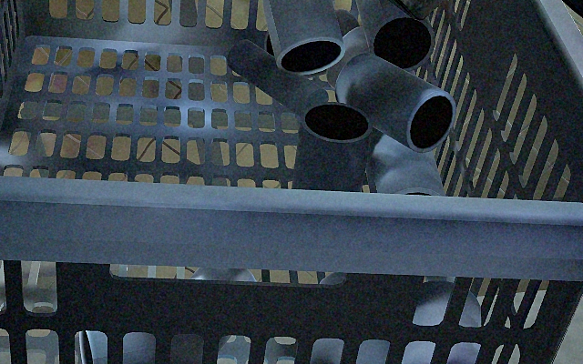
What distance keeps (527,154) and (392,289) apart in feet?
0.446

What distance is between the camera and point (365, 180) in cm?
67.5

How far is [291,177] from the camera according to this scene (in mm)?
669

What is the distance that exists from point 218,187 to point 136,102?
365 millimetres

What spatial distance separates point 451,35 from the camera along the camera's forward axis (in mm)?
646

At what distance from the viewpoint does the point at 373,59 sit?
644mm

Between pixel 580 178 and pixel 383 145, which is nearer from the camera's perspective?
pixel 580 178

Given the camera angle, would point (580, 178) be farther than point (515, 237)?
Yes

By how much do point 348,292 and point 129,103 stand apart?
0.350m

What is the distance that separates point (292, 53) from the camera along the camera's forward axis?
72.6cm

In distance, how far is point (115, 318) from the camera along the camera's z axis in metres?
0.407

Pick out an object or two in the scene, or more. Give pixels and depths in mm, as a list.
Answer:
- dark grey pipe (300, 90): 711 mm
- grey plastic basket (79, 232): 361 mm
- fitting (377, 92): 624 mm

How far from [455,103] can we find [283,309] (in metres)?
0.250

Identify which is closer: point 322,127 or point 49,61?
point 322,127

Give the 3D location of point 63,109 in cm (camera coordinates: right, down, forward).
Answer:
(-14.7, -4.7, 70.4)

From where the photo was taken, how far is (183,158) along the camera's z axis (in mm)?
673

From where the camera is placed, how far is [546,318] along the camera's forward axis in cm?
42.2

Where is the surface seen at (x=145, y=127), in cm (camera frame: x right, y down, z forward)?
(-9.3, -3.5, 69.7)
